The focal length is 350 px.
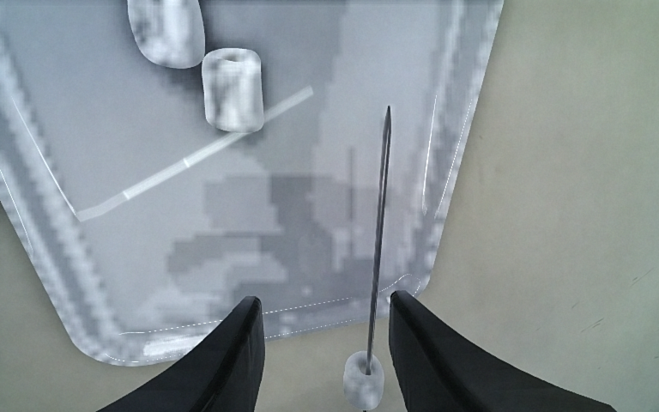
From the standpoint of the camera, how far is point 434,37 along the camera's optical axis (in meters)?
0.150

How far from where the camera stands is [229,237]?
0.562ft

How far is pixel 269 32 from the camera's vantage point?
0.129 m

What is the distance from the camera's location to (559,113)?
19.7 centimetres

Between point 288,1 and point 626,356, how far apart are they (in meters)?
0.530

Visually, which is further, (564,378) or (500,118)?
(564,378)

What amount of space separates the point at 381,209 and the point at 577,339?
356 millimetres

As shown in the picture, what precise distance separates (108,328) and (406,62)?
0.632 ft

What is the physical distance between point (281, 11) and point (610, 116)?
20.1 cm

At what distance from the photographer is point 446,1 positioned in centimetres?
14.4

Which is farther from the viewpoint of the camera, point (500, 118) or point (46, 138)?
point (500, 118)

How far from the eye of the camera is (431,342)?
8.0 cm

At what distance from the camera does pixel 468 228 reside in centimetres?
22.5

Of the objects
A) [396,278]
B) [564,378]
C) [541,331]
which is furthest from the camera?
[564,378]

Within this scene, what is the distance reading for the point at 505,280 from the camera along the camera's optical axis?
267mm

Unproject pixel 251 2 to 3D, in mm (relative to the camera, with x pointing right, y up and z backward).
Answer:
(-27, 71, -123)

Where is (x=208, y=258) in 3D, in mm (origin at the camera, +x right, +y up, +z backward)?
(-60, -26, -175)
